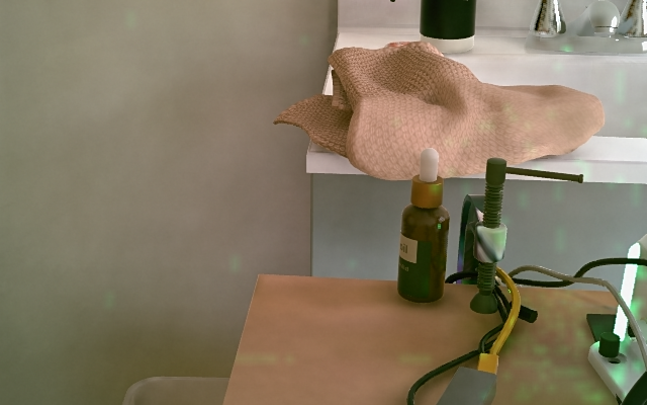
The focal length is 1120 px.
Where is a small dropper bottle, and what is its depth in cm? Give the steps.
Position in the image: (419, 235)
Endpoints: (419, 302), (430, 147)
Size in the image = sqrt((430 - 419)^2 + (302 - 147)^2) = 155 px
True size: about 11.5 cm
Distance = focal length * true size / size in the image = 1120 * 11.5 / 155 = 83.1 cm
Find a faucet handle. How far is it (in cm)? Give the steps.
Position in the image: (548, 24)
Endpoints: (533, 17), (563, 17)
Size in the image = 563 - 533 = 30 px
True size: about 3.6 cm
Distance = focal length * true size / size in the image = 1120 * 3.6 / 30 = 134.4 cm
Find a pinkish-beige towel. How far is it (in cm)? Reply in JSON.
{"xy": [408, 98], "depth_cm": 97.9}
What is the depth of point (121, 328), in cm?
160.5
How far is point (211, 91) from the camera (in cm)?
146.4
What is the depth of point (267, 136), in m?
1.48
